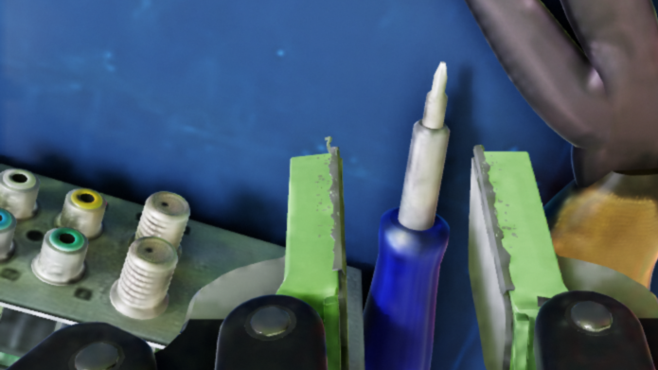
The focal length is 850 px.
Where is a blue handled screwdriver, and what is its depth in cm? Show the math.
Position in the image: (416, 255)
Edge pixels: (378, 241), (444, 250)
Size in the image = sqrt((444 - 378)^2 + (250 - 241)^2) = 67 px
Actual size: about 1.4 cm
Depth = focal length * actual size / size in the image = 850 * 1.4 / 67 = 17.8 cm
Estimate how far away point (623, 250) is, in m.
0.182
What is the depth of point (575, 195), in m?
0.182
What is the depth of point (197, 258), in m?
0.180
